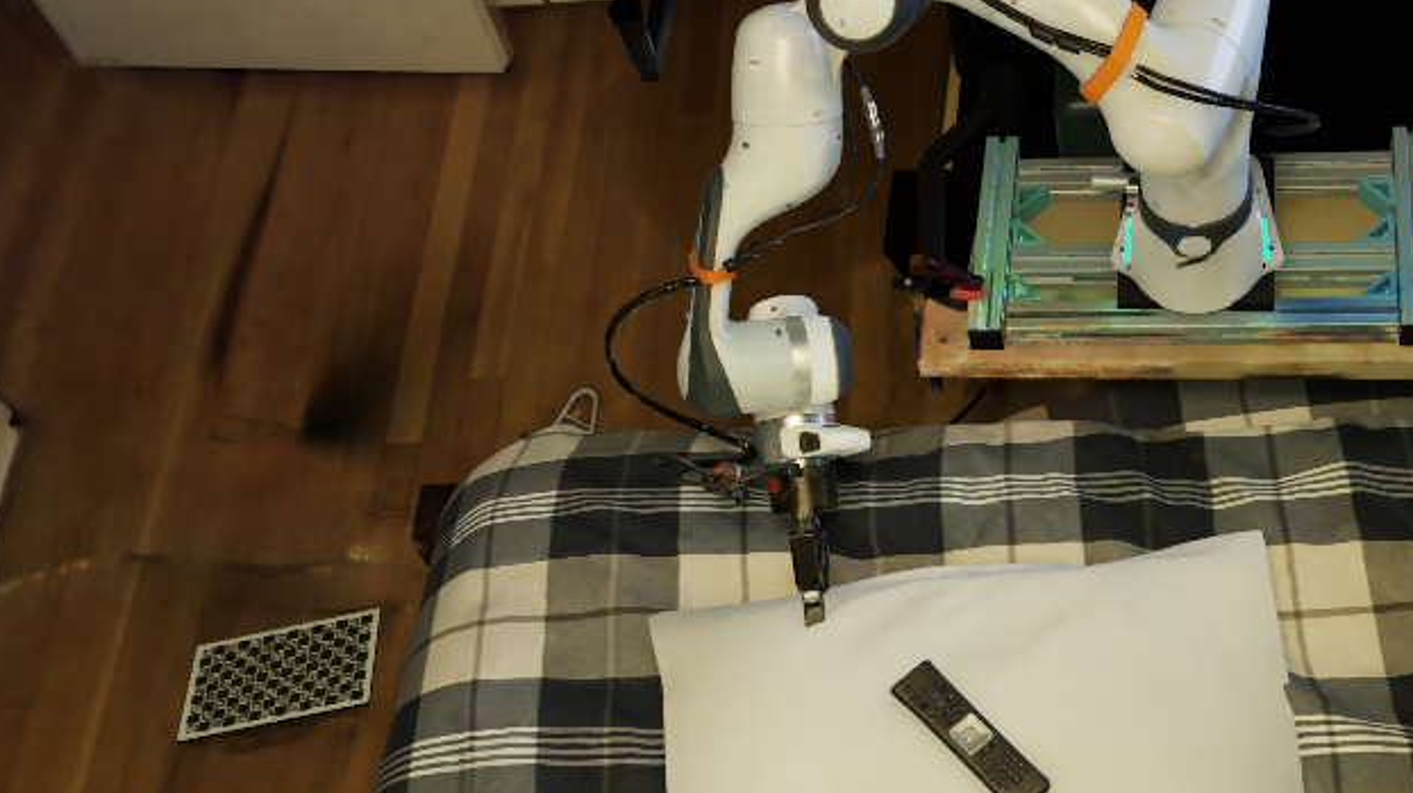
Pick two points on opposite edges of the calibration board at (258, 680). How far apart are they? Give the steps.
True size ≈ 29.6 cm
Edges: (186, 695), (374, 656)
Size in pixels = sqrt((374 - 186)^2 + (695 - 656)^2) = 192 px
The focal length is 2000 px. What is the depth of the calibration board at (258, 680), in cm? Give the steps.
Distance = focal length * true size / size in pixels = 2000 * 29.6 / 192 = 308.3 cm
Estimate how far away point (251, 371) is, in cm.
338.7
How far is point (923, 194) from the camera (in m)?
2.37
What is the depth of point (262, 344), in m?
3.41
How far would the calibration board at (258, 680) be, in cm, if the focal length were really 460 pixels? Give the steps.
Distance = focal length * true size / size in pixels = 460 * 29.6 / 192 = 70.9 cm
